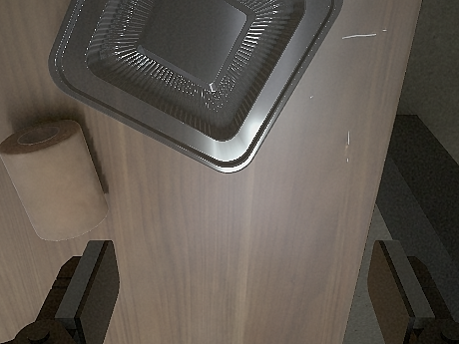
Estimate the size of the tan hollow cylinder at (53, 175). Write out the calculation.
Real size ~ 9.2 cm
Edge pixels: (34, 124), (76, 237)
Apparent size = sqrt((76 - 34)**2 + (237 - 124)**2) = 121 px
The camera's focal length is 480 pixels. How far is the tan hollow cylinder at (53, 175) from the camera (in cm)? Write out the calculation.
Distance = focal length * real size / apparent size = 480 * 9.2 / 121 = 36.5 cm
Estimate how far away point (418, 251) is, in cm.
90.7
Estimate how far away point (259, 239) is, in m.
0.447
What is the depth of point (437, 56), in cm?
121.2
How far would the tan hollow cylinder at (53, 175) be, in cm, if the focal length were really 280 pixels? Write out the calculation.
Distance = focal length * real size / apparent size = 280 * 9.2 / 121 = 21.3 cm
